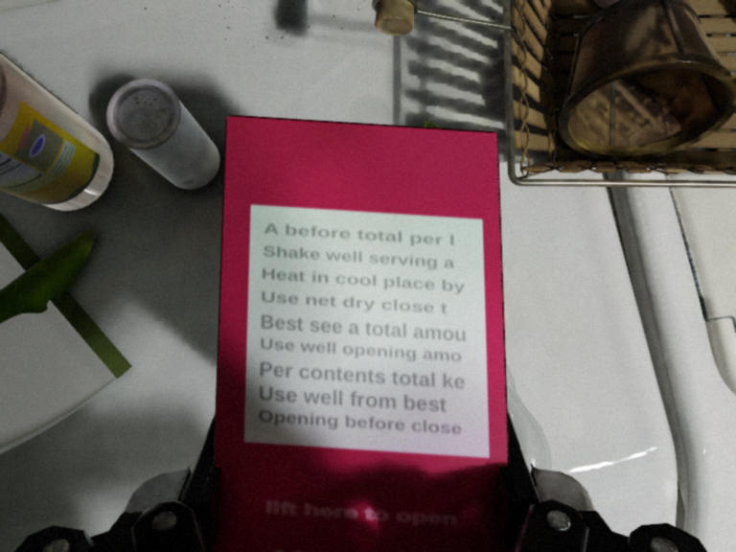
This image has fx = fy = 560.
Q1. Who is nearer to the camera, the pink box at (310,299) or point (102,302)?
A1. The pink box at (310,299)

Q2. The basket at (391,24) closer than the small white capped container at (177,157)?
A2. Yes

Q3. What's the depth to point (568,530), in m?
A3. Roughly 0.108 m

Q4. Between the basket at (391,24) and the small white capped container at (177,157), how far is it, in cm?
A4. Roughly 14.9 cm

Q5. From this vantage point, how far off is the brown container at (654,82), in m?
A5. Roughly 0.357 m

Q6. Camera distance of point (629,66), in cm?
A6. Roughly 29.0 cm

